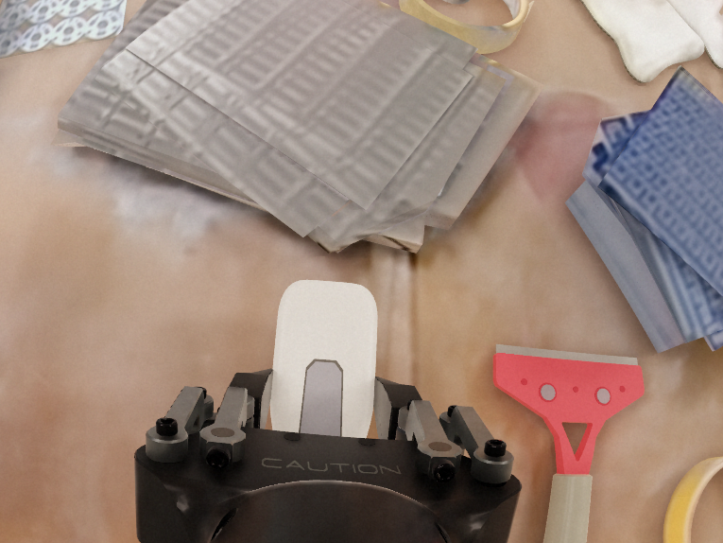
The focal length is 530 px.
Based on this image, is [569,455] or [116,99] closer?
[569,455]

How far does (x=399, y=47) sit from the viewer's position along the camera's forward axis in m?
0.318

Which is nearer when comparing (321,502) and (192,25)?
(321,502)

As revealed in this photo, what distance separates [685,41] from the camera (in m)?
0.388

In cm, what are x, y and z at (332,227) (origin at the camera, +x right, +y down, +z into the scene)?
(-1.5, -2.3, 27.7)

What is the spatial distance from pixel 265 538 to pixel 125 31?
0.339 metres

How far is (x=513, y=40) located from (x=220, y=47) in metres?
0.223

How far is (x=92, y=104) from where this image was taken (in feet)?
0.938

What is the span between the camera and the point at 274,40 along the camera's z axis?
1.018ft

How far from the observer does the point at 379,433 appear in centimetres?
19.6

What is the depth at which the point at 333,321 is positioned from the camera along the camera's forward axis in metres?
0.229

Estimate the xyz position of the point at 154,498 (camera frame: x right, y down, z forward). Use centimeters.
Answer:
(-4.5, 5.1, 10.5)

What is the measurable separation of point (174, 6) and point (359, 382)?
10.94 inches

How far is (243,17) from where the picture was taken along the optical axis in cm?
31.4

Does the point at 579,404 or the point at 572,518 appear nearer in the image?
the point at 572,518

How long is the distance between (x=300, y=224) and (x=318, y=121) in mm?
64

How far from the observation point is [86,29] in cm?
33.8
